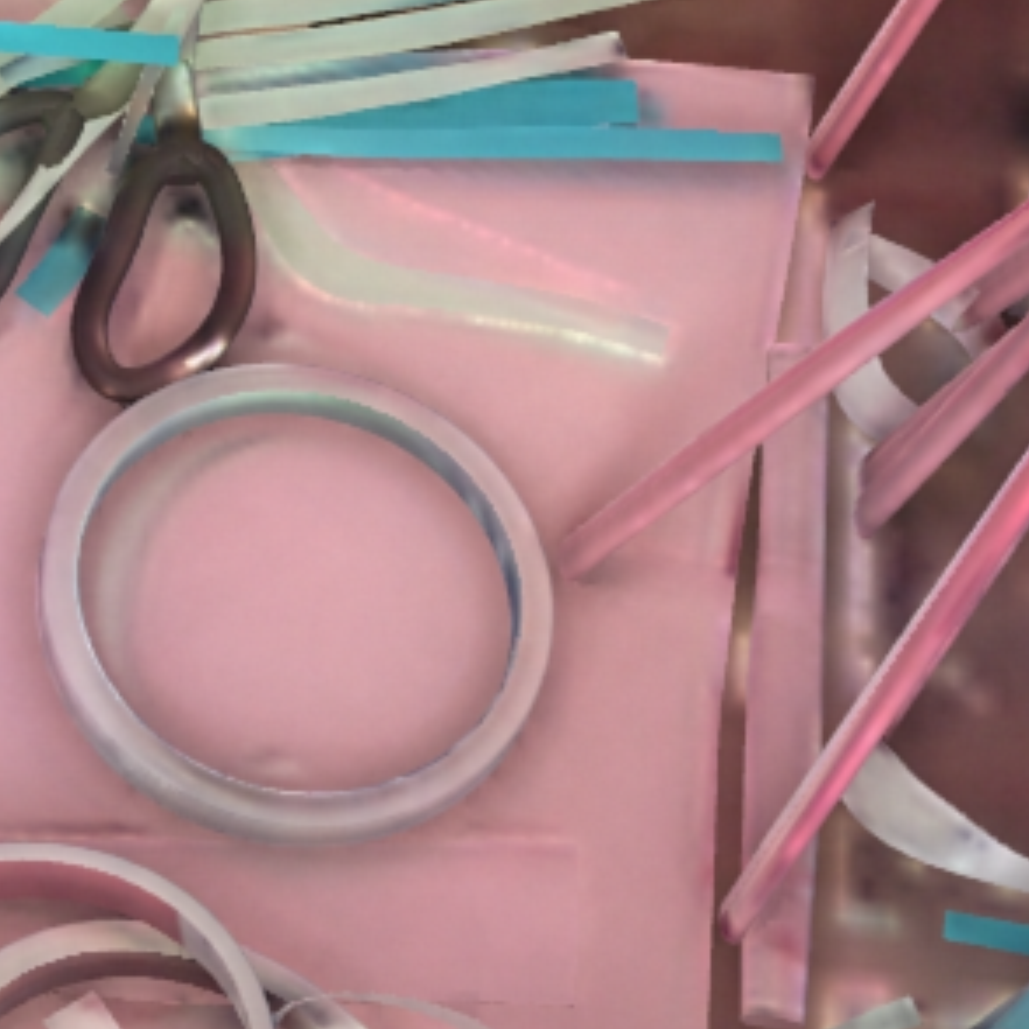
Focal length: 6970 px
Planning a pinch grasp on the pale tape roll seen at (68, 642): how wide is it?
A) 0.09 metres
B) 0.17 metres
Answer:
A
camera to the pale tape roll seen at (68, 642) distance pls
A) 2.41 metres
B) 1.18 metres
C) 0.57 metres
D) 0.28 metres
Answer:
B
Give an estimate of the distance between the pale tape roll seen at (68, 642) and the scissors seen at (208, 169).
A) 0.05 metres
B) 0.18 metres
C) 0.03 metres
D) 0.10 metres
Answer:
D
